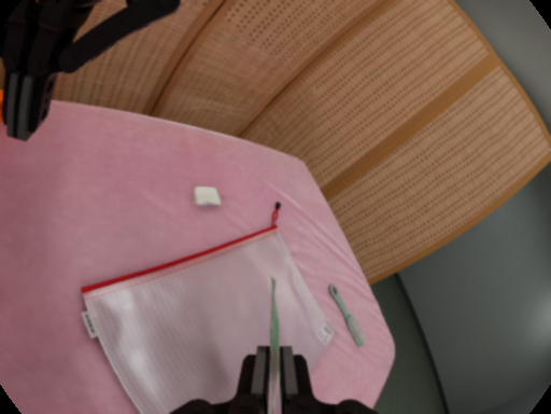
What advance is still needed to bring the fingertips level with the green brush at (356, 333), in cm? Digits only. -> 29.8
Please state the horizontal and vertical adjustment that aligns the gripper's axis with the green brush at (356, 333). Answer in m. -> 0.179 right, then 0.218 down
